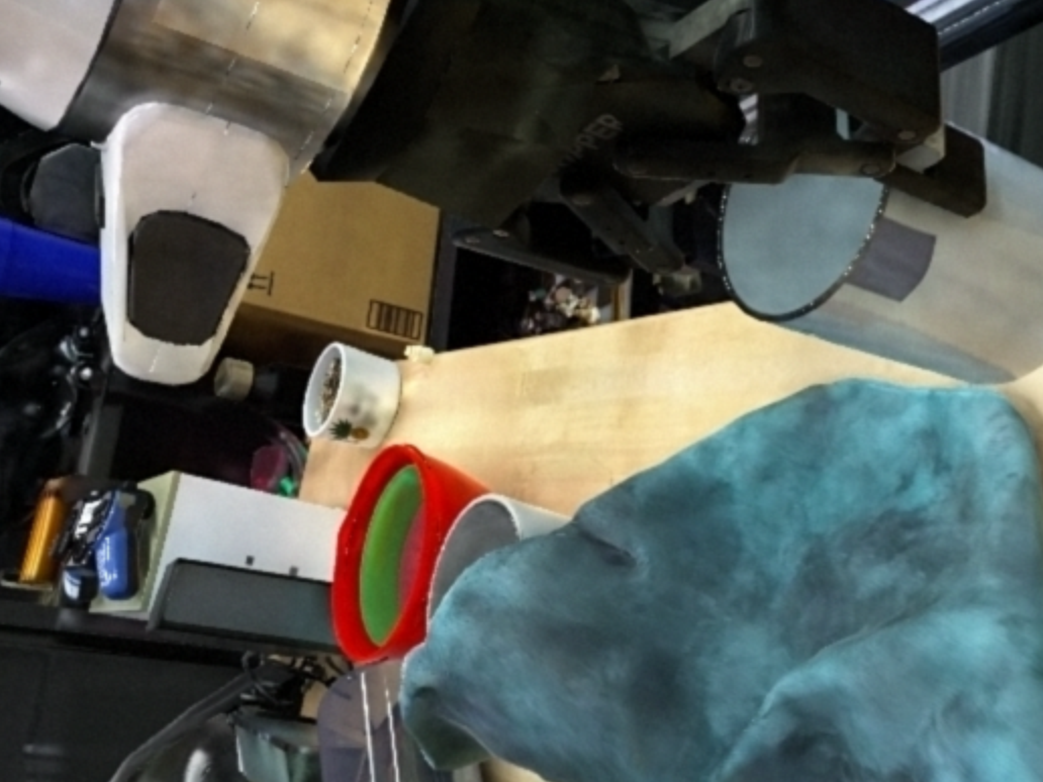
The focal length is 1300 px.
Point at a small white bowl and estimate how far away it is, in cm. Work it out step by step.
Location: (370, 421)
Endpoints: (342, 442), (364, 351)
Apparent size = sqrt((364 - 342)**2 + (442 - 351)**2) = 94 px
True size ~ 7.7 cm
Depth = focal length * true size / apparent size = 1300 * 7.7 / 94 = 106.5 cm
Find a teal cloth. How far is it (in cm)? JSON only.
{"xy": [886, 550], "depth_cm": 54.4}
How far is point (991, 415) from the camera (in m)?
0.528
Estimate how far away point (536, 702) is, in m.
0.590
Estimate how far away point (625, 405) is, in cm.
79.4
